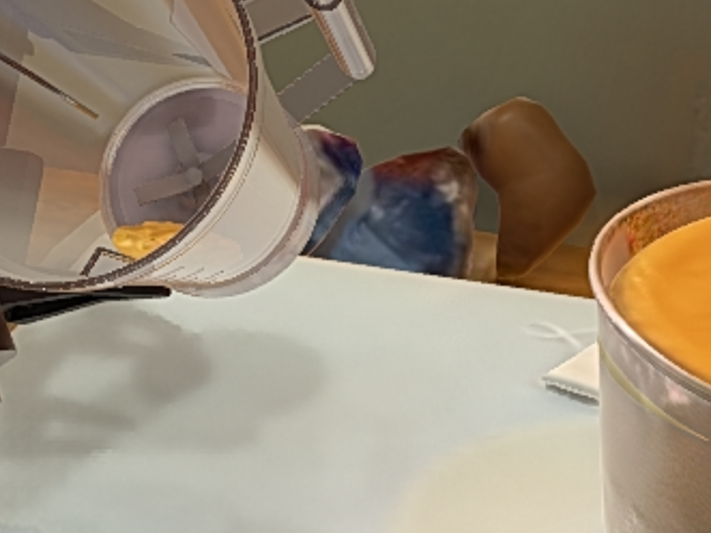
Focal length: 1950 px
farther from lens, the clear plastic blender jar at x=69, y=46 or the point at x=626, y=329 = The clear plastic blender jar at x=69, y=46
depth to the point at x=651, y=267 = 69.1cm
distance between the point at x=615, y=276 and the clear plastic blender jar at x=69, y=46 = 22.6cm
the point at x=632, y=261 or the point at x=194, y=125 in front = The point at x=632, y=261
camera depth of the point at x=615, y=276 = 70.7cm
